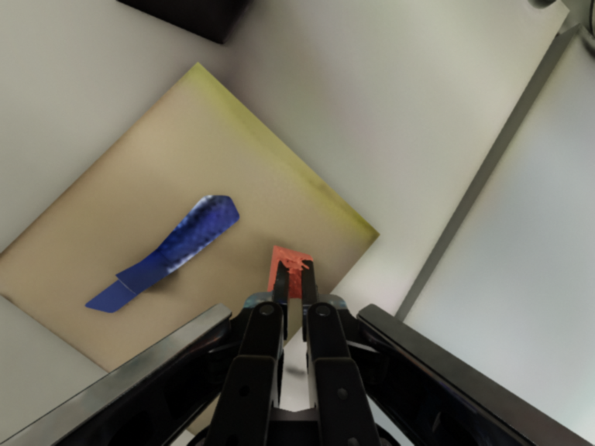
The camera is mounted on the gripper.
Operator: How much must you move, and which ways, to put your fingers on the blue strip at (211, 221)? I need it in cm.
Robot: left by 5.8 cm, then up by 2.3 cm, then forward by 2.7 cm
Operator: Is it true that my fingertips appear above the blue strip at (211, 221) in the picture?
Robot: no
